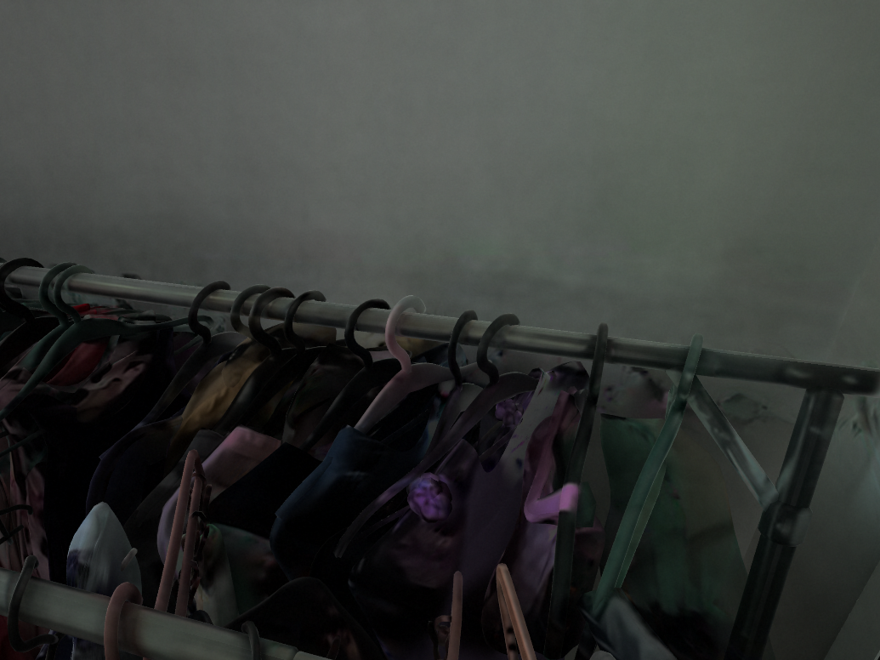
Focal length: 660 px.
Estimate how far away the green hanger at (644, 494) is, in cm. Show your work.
Real size: about 21.7 cm
Opposite edges: (607, 595), (703, 336)
Size in pixels = sqrt((703 - 607)^2 + (595 - 336)^2) = 276 px
Distance = focal length * real size / size in pixels = 660 * 21.7 / 276 = 51.9 cm
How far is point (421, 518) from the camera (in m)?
0.566
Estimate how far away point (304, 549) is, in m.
0.588
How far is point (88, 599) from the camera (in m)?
0.345
